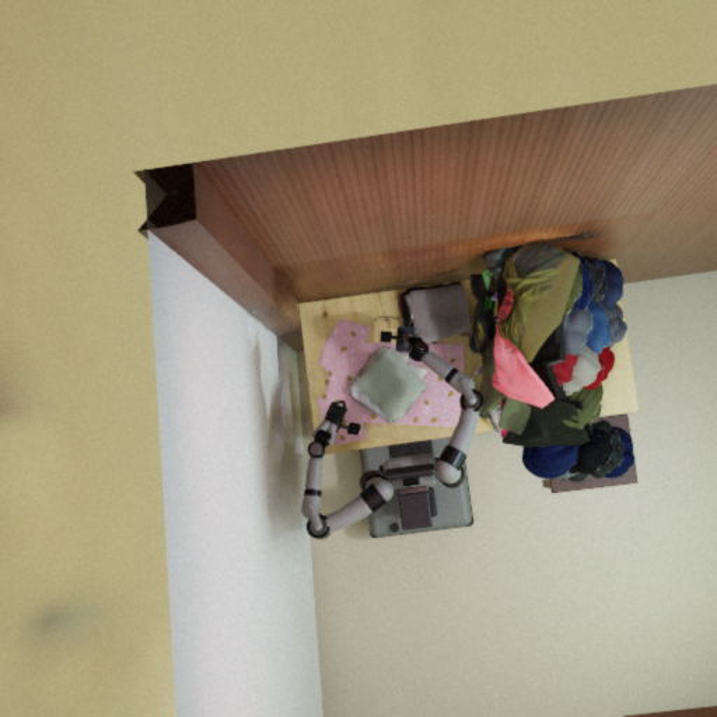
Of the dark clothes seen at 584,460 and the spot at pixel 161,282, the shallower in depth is the spot at pixel 161,282.
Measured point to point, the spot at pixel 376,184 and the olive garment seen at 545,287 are 4.0 ft apart.
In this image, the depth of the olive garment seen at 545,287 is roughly 12.5 ft.
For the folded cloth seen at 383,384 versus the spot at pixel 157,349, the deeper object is the folded cloth seen at 383,384.
